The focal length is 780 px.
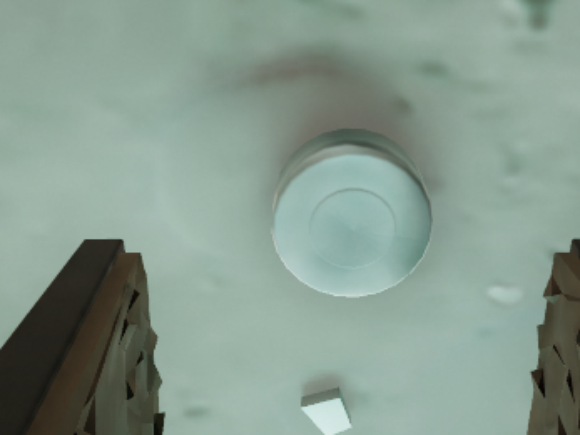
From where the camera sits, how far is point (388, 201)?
10.6 cm

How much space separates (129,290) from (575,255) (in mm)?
44

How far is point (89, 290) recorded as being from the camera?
0.071 metres

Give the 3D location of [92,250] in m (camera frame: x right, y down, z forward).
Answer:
(-0.020, 0.003, 0.078)

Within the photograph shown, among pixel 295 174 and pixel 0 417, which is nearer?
pixel 0 417

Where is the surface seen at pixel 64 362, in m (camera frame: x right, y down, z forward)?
(-0.018, 0.011, 0.062)

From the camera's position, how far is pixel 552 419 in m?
0.077

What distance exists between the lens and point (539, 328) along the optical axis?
8.1cm

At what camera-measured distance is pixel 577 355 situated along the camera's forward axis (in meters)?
0.071

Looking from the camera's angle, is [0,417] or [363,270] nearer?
[0,417]

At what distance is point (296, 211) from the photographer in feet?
0.352

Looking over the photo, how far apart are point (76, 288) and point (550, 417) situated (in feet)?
0.159

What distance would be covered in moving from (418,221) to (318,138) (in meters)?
0.019

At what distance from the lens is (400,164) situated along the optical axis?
4.14 inches

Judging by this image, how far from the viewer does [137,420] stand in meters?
0.076

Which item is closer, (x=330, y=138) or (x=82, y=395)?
(x=82, y=395)

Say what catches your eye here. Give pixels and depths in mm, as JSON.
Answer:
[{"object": "round cap", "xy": [330, 226], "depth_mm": 108}, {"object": "white chip", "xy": [328, 420], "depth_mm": 131}]
